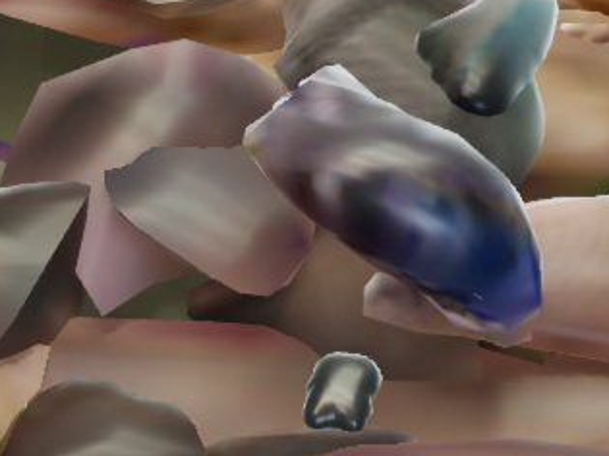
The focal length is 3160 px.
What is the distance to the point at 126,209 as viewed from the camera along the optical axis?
408mm

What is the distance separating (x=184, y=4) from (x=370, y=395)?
0.143 metres

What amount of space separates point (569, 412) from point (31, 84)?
0.110 metres

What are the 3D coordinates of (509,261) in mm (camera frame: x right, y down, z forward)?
(25, 4, 381)

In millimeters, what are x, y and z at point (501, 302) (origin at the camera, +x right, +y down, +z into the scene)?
(24, 9, 385)

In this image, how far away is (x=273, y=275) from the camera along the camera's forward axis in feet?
1.340

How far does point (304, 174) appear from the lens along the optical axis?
37.3 centimetres

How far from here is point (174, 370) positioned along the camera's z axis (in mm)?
406

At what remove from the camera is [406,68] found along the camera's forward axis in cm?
44.7

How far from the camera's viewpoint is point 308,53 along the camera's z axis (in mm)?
448

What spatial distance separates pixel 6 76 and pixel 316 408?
16.3 cm

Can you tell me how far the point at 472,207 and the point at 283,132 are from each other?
0.024 metres

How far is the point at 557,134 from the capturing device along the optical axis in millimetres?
462

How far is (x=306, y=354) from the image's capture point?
40.9 centimetres

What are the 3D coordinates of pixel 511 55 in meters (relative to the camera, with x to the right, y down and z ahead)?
(0.028, -0.023, 0.424)

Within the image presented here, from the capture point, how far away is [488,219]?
37.7 cm
